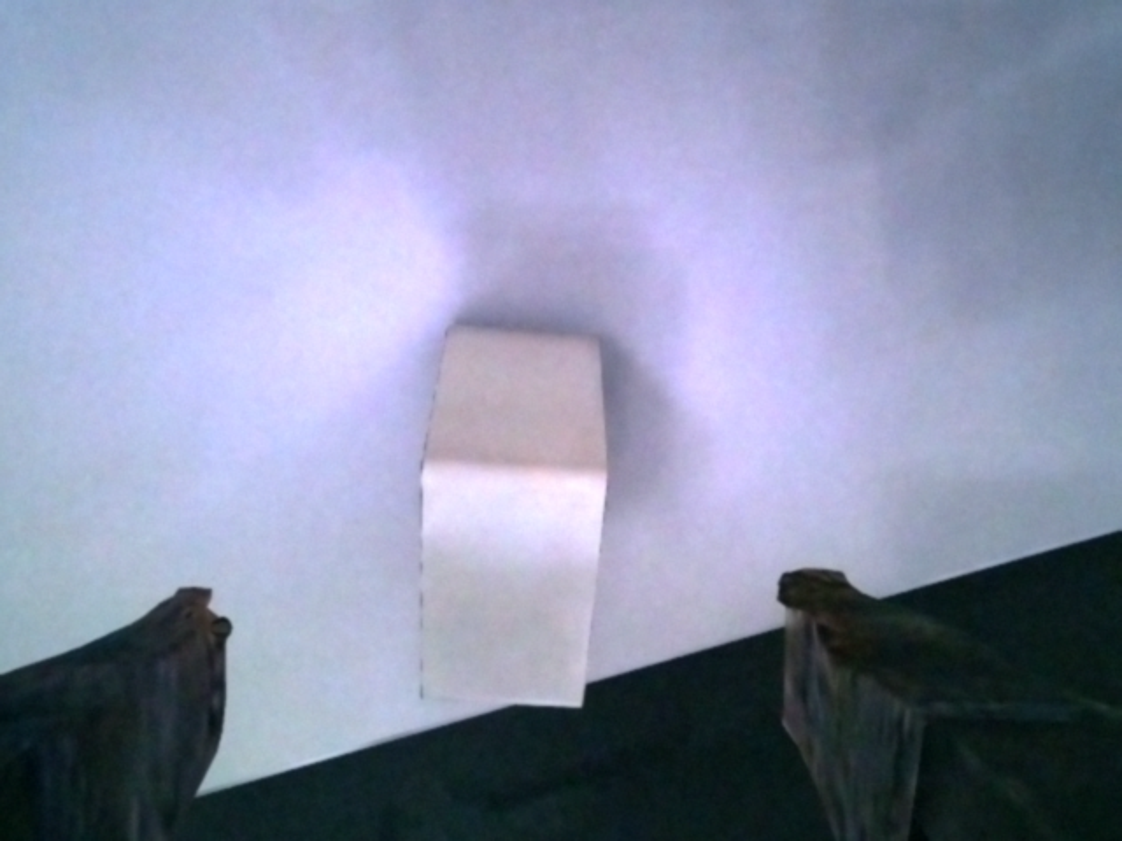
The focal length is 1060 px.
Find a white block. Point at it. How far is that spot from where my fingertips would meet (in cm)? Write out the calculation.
Where the fingertips would meet: at (501, 618), depth ≈ 9.6 cm
White block: at (477, 505), depth ≈ 11.8 cm
Forward = object depth − fingertip depth = 11.8 − 9.6 = 2.2 cm
Right of the fingertips ≈ -0.4 cm
Down from the fingertips ≈ -0.9 cm
Distance = √(forward² + right² + down²) = √(2.2² + (-0.4)² + (-0.9)²) = 2.4 cm
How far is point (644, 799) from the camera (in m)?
0.20
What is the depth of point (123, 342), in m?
0.15
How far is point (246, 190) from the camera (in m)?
0.14
